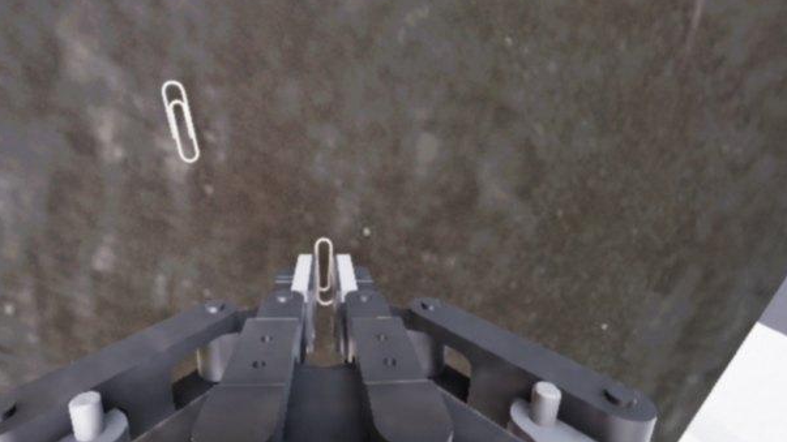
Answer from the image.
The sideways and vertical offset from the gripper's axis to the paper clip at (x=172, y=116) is 5cm left and 6cm up.
